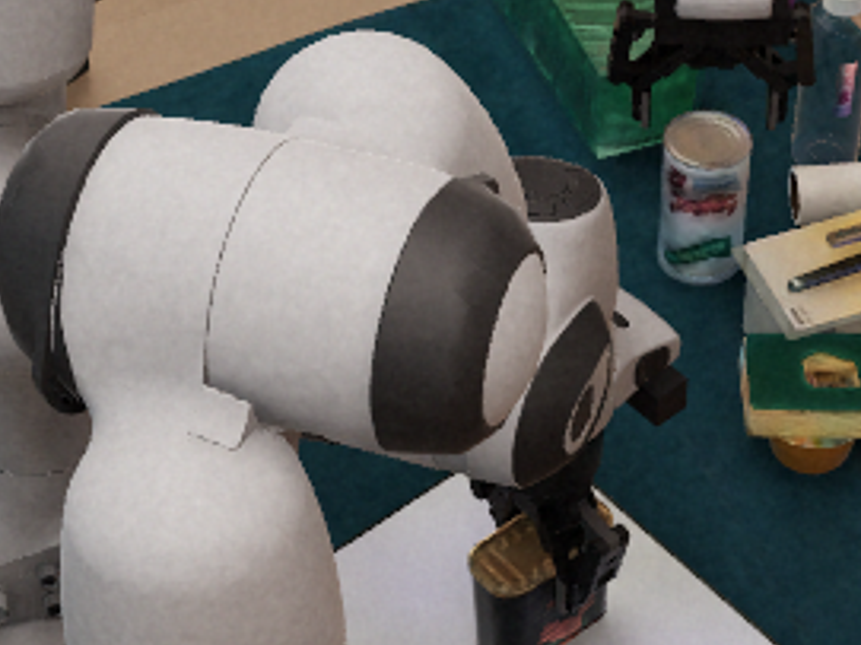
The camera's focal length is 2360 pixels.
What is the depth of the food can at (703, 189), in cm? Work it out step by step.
Real size ≈ 12.8 cm
Opposite edges: (697, 276), (710, 111)
Apparent size = √((710 − 697)² + (276 − 111)²) = 166 px
Distance = focal length × real size ÷ apparent size = 2360 × 12.8 ÷ 166 = 182.0 cm
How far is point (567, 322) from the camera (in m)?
1.267
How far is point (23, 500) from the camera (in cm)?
152.2
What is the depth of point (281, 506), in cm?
86.6
